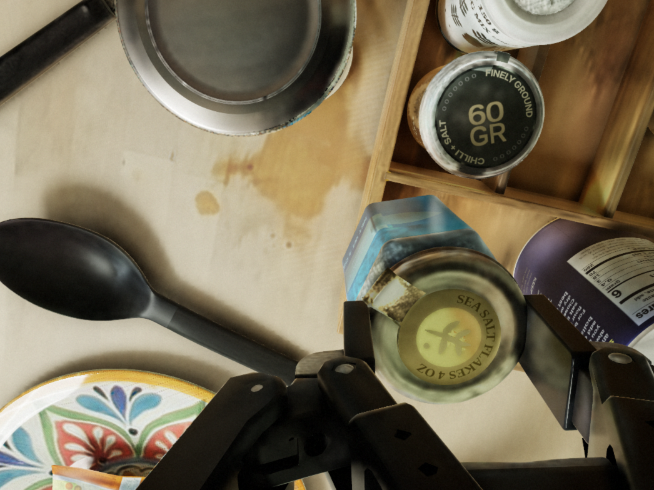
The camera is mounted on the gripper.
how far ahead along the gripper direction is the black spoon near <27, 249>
17.8 cm.
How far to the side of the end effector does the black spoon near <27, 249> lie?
Left by 22.8 cm.
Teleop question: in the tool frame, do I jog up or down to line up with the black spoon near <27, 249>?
Down.
